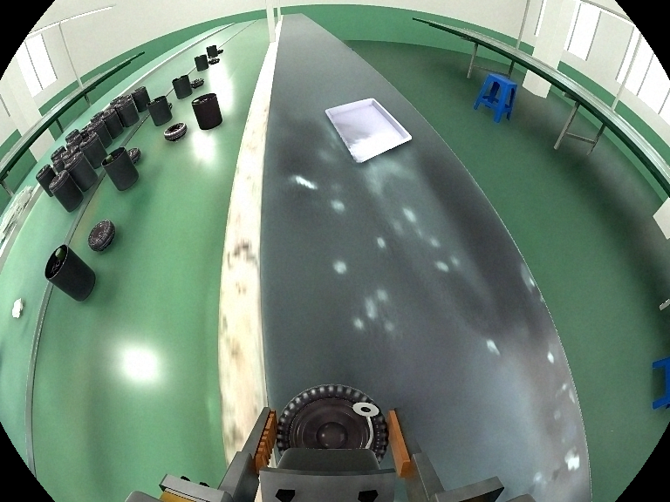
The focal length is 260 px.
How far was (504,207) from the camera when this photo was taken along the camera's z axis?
1.389 m

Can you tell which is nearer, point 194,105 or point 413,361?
point 413,361

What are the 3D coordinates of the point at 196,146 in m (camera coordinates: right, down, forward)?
(-0.298, -0.225, 0.473)

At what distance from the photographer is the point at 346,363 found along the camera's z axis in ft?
0.721

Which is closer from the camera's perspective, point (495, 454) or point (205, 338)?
point (495, 454)

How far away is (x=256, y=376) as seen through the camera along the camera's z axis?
20.9 centimetres

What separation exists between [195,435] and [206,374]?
6.9 centimetres

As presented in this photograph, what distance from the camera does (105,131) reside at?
508 mm

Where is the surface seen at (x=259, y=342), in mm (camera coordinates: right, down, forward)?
(-71, 87, 228)

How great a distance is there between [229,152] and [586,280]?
75.87 inches

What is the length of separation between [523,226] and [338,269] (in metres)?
1.559

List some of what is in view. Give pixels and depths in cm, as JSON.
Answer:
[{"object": "white tray", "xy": [376, 131], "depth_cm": 44.0}, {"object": "black cylindrical container", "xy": [71, 282], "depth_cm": 23.1}, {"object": "white rail", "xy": [232, 344], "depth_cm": 22.5}]

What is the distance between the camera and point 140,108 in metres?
0.652

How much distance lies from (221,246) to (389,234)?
0.714 feet

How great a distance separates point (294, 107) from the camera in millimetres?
509

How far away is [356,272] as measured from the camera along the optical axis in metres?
0.275

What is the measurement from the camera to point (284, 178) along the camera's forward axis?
1.192 feet
